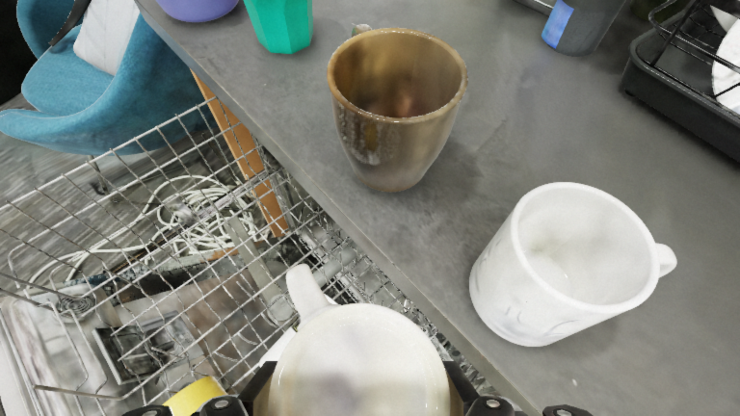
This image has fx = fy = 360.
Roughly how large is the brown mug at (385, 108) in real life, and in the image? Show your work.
True span ≈ 12.5 cm
Edges: (359, 179), (414, 30)
Span in the image = sqrt((414 - 359)^2 + (179 - 30)^2) = 159 px
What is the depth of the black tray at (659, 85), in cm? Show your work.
True span ≈ 13.7 cm
Edges: (628, 46), (726, 154)
Span in the image = sqrt((726 - 628)^2 + (154 - 46)^2) = 146 px
Depth = focal length * true span / span in the image = 360 * 13.7 / 146 = 33.8 cm
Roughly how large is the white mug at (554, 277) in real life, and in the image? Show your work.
True span ≈ 11.7 cm
Edges: (499, 335), (626, 205)
Span in the image = sqrt((626 - 499)^2 + (335 - 205)^2) = 182 px
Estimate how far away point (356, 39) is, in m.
0.270
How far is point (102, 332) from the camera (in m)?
0.526
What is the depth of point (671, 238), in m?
0.307
